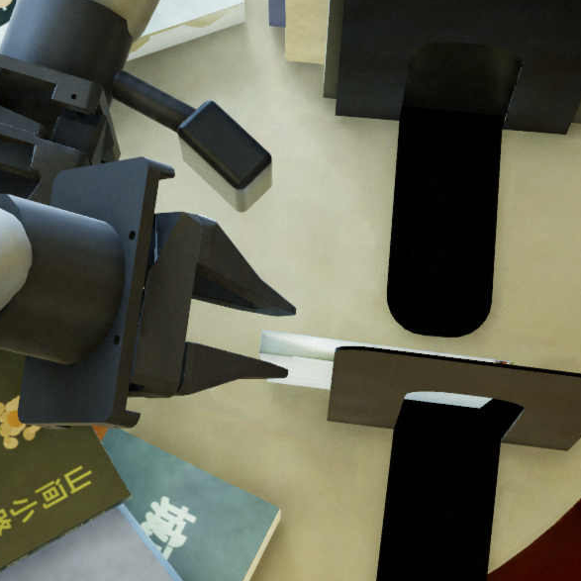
Find the distance between the black bookend near <545, 8> and the camera. Answer in a sentence. Answer: It's roughly 873 mm from the lens.
How far from the camera would you say point <482, 112> is? Tell me briefly. Answer: About 1024 mm.
Point <490, 119> — depth? Tell me briefly. Answer: About 1026 mm.
If I'm looking through this camera, how far away is point <235, 192>? Answer in a sentence. Answer: The camera is 919 mm from point <235, 192>.
